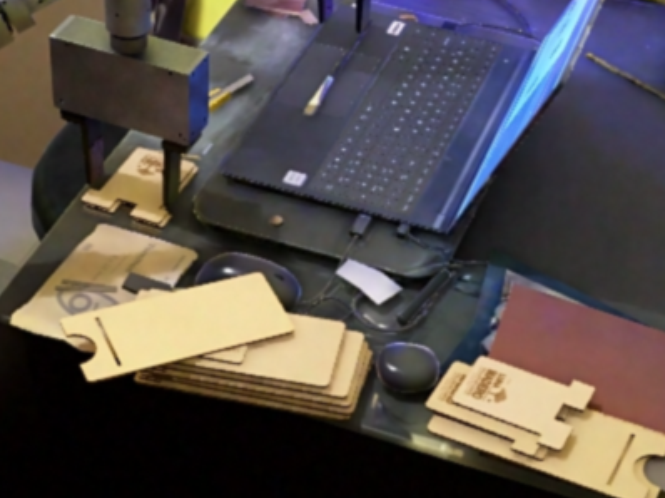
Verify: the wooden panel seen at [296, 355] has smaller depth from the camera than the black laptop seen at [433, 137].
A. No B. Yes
B.
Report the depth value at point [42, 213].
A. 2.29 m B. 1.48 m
A.
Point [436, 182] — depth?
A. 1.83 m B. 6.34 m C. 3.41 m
A.
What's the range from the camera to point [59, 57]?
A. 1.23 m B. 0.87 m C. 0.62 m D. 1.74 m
D.
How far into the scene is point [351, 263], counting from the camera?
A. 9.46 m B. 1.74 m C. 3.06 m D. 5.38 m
B.
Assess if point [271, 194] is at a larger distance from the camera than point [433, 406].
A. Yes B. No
A.
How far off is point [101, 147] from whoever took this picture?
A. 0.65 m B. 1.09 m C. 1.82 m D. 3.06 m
C.
